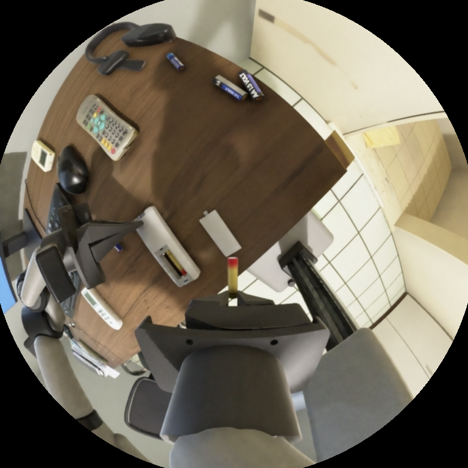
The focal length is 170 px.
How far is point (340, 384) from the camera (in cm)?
15.1
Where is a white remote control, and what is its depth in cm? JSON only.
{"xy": [155, 225], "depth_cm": 21.0}
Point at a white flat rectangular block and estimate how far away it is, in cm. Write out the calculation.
Location: (214, 226)
Endpoints: (204, 211), (233, 252)
Apparent size = √((233 - 204)² + (252 - 211)²) = 50 px
Real size ≈ 7.0 cm
Distance = focal length · real size / apparent size = 170 · 7.0 / 50 = 23.8 cm
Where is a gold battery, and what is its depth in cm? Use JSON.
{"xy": [230, 287], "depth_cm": 16.6}
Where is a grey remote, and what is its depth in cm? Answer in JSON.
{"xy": [117, 131], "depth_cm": 16.0}
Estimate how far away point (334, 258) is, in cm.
105.3
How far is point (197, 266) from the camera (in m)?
0.24
